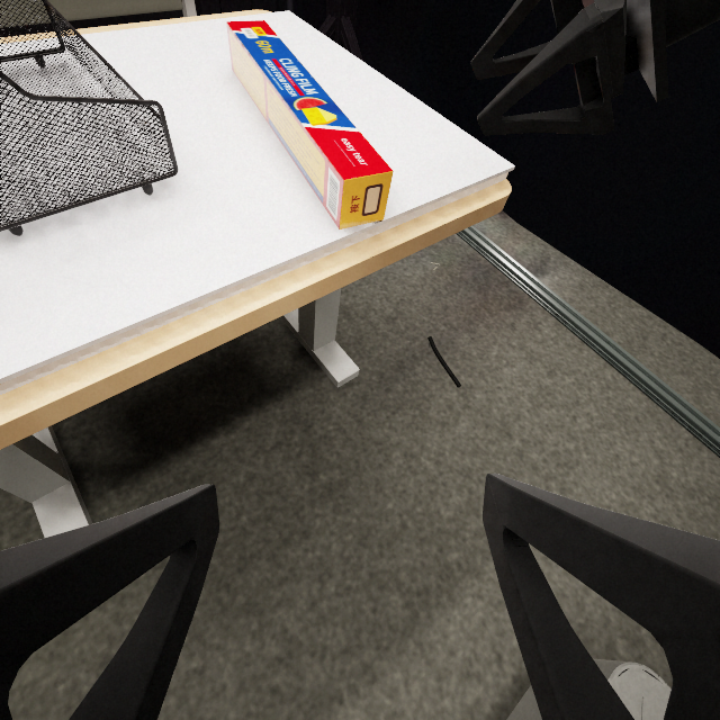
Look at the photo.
**Question:** By how much, and which way, is the spot at (529,75) off to the side of the gripper, in cm?
**Answer:** 10 cm right

**Question:** Need to align with the spot at (566,38): what's my horizontal and vertical correction, in cm?
**Answer:** 12 cm right / 18 cm up

**Question:** Test item: indicate whether the spot at (345,132) is located left or right of the gripper.
**Answer:** left

